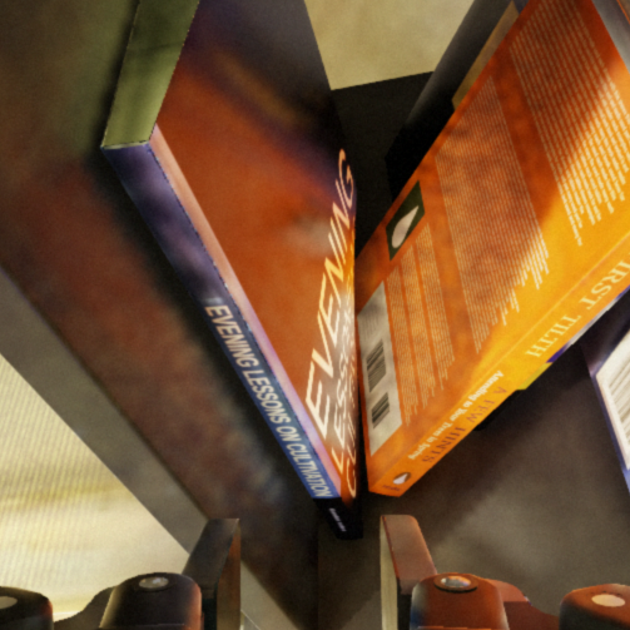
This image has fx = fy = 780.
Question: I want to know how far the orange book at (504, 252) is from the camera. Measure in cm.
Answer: ~29.6 cm.

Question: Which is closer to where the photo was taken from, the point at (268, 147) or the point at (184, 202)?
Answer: The point at (184, 202).

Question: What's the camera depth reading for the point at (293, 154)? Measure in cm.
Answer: ~29.0 cm.

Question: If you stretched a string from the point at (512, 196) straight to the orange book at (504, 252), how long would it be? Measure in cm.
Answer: ~2.2 cm.

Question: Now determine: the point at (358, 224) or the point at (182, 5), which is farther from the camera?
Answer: The point at (358, 224).

